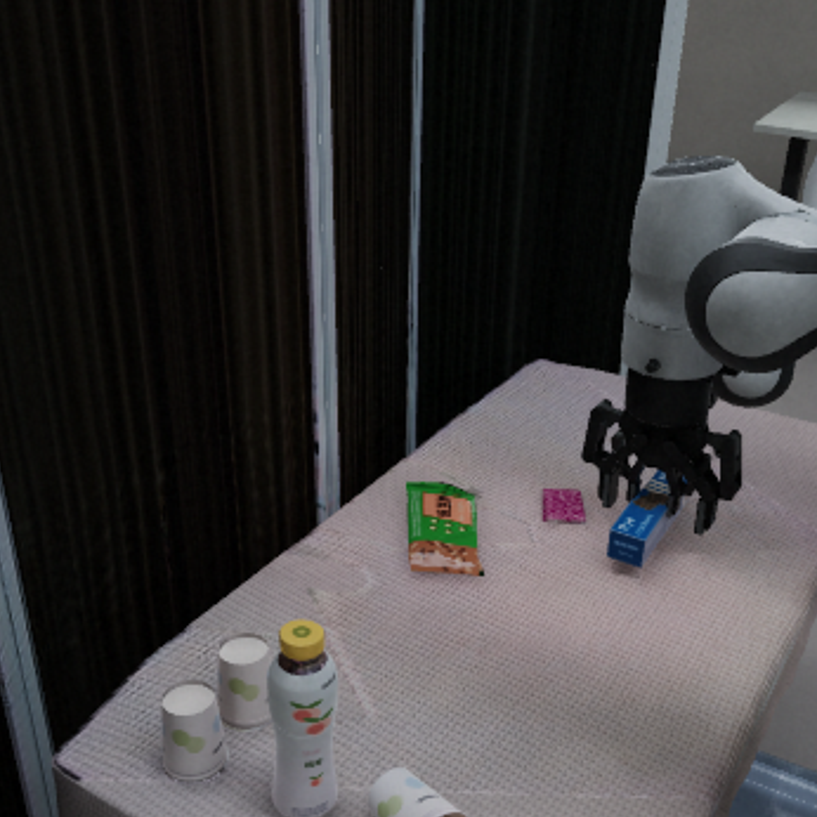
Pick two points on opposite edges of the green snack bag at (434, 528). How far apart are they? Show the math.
Real size ≈ 9.4 cm
Endpoints: (409, 528), (476, 528)
Size in the image = 476 − 409 = 67 px
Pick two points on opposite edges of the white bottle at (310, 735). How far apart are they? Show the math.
Real size ≈ 5.6 cm
Endpoints: (273, 735), (332, 735)
Size in the image = 332 − 273 = 59 px
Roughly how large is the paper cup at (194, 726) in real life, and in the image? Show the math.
Real size ≈ 10.4 cm
Endpoints: (194, 680), (194, 783)
Size in the image = 783 − 680 = 103 px
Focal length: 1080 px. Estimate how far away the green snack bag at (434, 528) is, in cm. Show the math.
Depth = focal length × real size ÷ size in the image = 1080 × 9.4 ÷ 67 = 151.5 cm
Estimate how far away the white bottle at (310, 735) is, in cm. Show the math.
Depth = focal length × real size ÷ size in the image = 1080 × 5.6 ÷ 59 = 102.5 cm
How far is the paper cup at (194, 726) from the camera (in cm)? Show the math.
Depth = focal length × real size ÷ size in the image = 1080 × 10.4 ÷ 103 = 109.0 cm
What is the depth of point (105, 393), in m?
1.266
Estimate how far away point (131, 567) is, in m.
1.391
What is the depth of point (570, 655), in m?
1.303
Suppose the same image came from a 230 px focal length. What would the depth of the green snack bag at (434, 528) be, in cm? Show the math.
Depth = focal length × real size ÷ size in the image = 230 × 9.4 ÷ 67 = 32.3 cm
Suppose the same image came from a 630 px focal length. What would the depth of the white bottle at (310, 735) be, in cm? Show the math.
Depth = focal length × real size ÷ size in the image = 630 × 5.6 ÷ 59 = 59.8 cm
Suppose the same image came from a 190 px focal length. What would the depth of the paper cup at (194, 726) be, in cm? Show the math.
Depth = focal length × real size ÷ size in the image = 190 × 10.4 ÷ 103 = 19.2 cm
